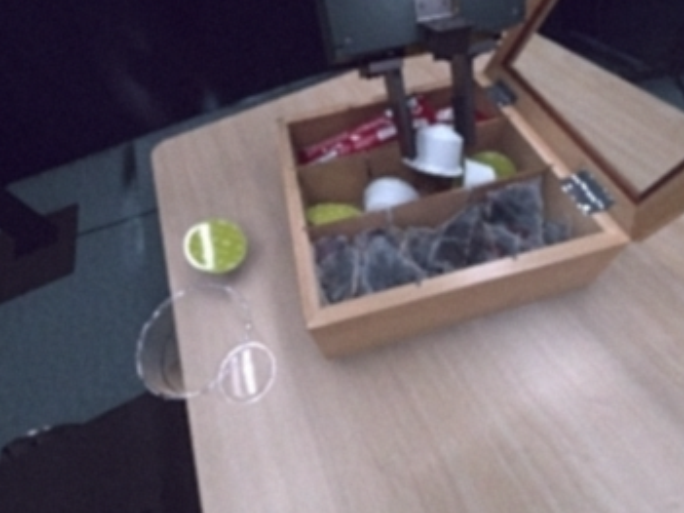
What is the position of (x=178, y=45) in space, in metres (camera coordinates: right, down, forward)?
(-0.661, -0.865, 1.331)

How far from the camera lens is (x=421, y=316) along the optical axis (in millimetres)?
262

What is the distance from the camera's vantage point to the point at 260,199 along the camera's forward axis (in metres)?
0.398

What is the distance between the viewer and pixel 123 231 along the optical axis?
131.3 centimetres

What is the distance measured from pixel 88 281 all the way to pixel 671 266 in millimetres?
1459

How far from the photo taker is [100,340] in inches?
43.47

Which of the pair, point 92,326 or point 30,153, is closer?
point 92,326

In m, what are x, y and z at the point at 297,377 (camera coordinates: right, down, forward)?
(-0.035, 0.092, 0.296)

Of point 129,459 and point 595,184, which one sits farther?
point 129,459

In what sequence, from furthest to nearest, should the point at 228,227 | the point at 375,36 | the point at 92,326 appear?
1. the point at 92,326
2. the point at 228,227
3. the point at 375,36

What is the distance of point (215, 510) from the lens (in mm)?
263

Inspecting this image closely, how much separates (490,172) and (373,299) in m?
0.160

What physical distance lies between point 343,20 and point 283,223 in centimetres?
20.9

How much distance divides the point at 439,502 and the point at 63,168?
1925 mm

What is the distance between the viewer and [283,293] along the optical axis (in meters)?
0.335

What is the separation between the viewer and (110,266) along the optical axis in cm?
123.9

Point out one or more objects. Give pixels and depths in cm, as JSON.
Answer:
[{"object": "white coffee capsule", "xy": [431, 141], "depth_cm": 27.1}, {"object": "stick sachet", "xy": [330, 145], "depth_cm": 35.8}, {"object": "clear plastic cup", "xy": [209, 352], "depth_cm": 29.1}, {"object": "pyramid tea bag", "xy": [476, 236], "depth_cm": 25.6}]

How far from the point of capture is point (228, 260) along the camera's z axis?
0.331 m
